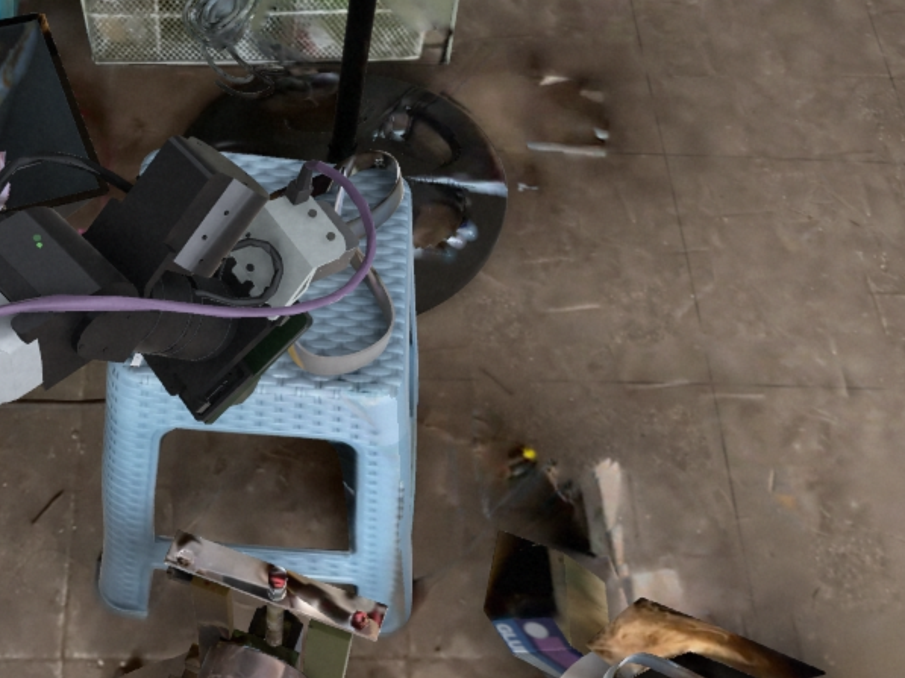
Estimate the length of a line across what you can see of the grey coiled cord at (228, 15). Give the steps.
Real span ≈ 10.2 cm
Edge pixels: (184, 27), (257, 9)
Span in pixels = √((257 − 184)² + (27 − 9)²) = 75 px
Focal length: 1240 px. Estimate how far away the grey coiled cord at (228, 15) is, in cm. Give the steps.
Depth = focal length × real span / span in pixels = 1240 × 10.2 / 75 = 168.6 cm
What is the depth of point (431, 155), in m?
1.87
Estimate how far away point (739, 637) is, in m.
1.22
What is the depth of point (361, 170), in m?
1.24
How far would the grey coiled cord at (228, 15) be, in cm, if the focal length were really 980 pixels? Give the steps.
Depth = focal length × real span / span in pixels = 980 × 10.2 / 75 = 133.3 cm
